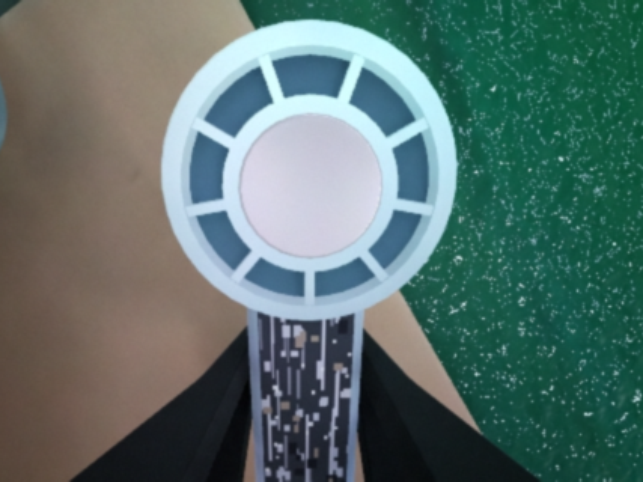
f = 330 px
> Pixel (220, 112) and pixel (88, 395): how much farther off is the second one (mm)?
108 millimeters
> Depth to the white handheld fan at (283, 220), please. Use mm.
56 millimeters
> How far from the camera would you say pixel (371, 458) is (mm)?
86 millimeters
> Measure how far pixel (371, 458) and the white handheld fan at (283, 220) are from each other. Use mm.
70 millimeters
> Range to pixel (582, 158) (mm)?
178 millimeters
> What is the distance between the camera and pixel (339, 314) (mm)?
63 millimeters
